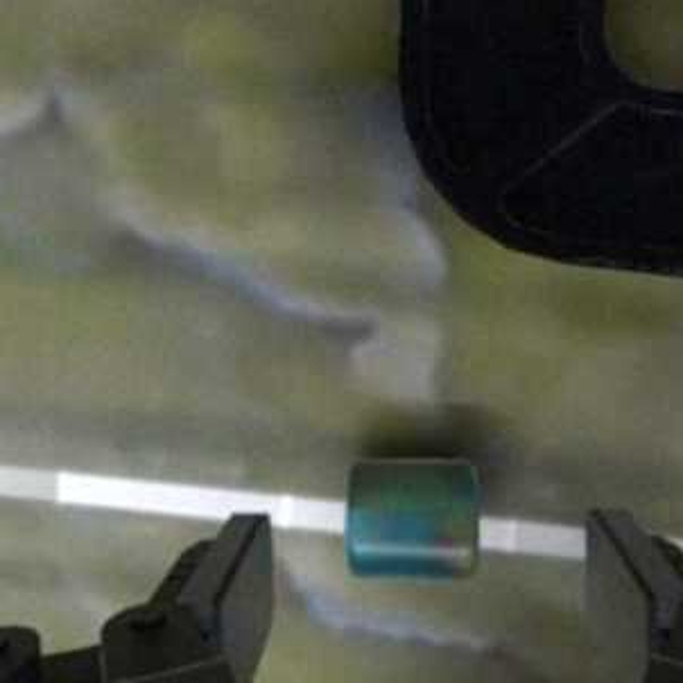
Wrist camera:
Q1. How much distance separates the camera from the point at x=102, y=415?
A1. approx. 193 mm

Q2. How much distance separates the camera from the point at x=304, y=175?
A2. approx. 171 mm

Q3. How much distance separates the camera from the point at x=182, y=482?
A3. approx. 197 mm

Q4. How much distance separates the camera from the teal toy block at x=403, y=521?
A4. approx. 169 mm

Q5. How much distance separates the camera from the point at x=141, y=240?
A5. approx. 179 mm

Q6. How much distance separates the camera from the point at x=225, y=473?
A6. approx. 196 mm

